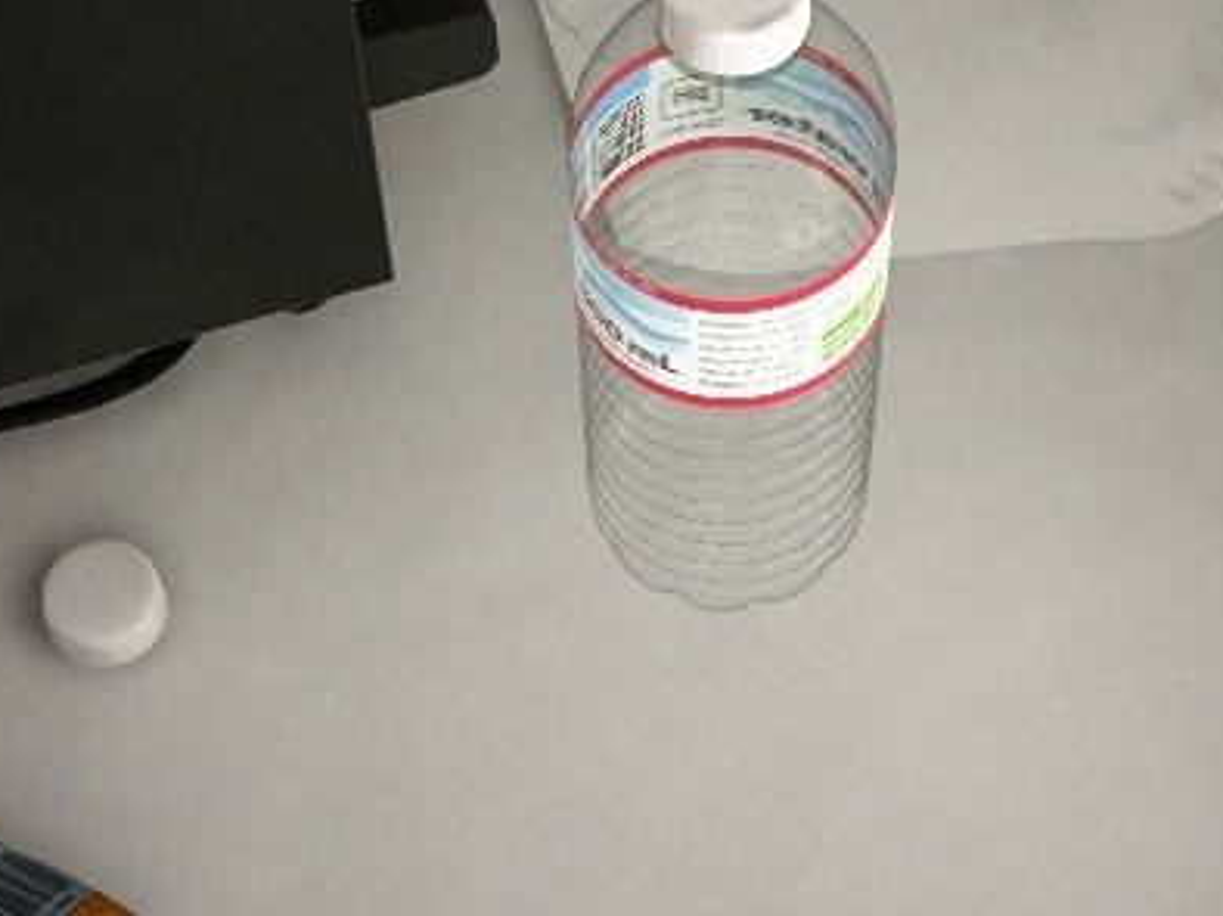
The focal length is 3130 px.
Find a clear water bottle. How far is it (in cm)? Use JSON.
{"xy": [762, 318], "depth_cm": 58.7}
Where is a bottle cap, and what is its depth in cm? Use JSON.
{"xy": [103, 622], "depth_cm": 69.5}
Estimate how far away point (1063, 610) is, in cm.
69.7
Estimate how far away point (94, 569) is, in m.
0.70
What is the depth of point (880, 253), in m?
0.60
